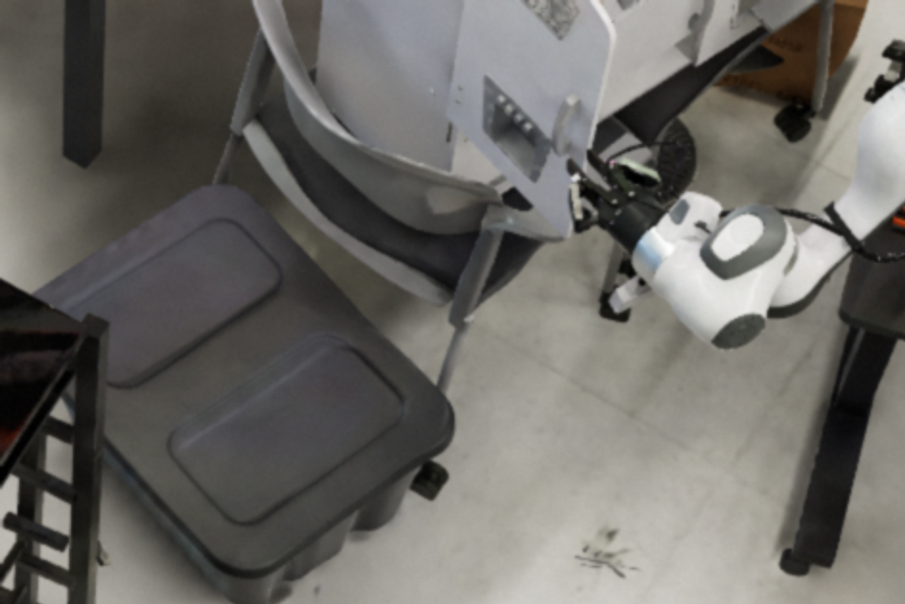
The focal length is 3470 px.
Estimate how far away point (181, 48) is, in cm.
575.0
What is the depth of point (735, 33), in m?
5.256
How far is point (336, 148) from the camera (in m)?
4.946
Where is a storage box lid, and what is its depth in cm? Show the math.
Pixel: (188, 303)
Edge pixels: (115, 460), (345, 295)
Span in pixels = sqrt((345 - 115)^2 + (460 - 295)^2) = 283 px
Real span: about 43.7 cm
Distance = focal length * real span / span in pixels = 3470 * 43.7 / 283 = 535.8 cm
